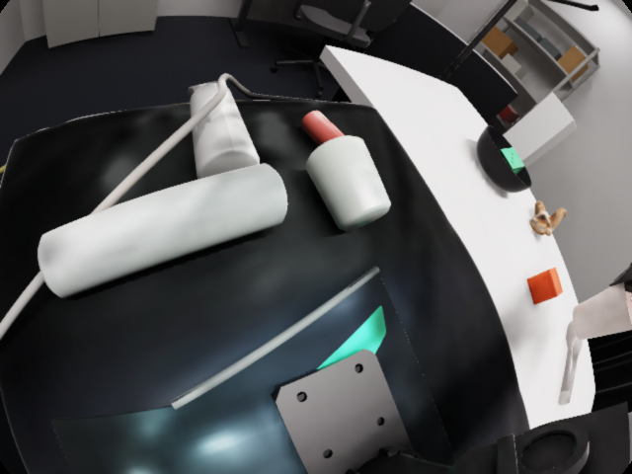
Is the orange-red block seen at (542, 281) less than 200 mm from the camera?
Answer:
no
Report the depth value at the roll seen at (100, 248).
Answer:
Its depth is about 96 mm.
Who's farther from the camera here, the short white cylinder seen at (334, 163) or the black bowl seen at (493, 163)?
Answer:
The black bowl is further away.
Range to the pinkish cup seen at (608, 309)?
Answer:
Roughly 212 mm from the viewpoint.
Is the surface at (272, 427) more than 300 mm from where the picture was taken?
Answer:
no
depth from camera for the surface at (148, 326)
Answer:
Depth: 122 mm.
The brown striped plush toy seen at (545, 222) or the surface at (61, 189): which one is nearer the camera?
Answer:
It's the surface at (61, 189).
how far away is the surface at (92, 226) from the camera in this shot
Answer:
Close to 96 mm.
